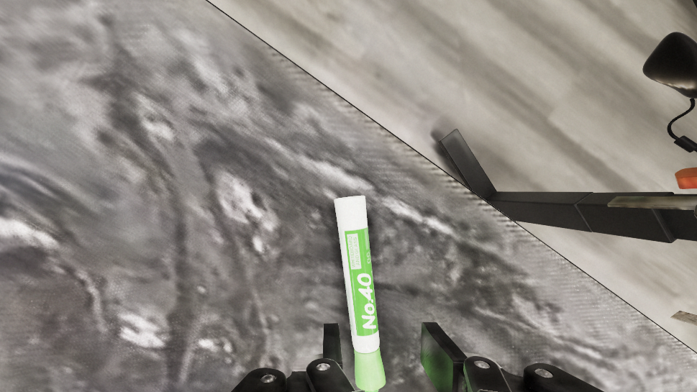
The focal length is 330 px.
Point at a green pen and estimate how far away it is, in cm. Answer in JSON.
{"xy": [362, 332], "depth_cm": 19.2}
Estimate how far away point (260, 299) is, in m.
0.20
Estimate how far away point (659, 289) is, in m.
1.28
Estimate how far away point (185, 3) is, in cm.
18.4
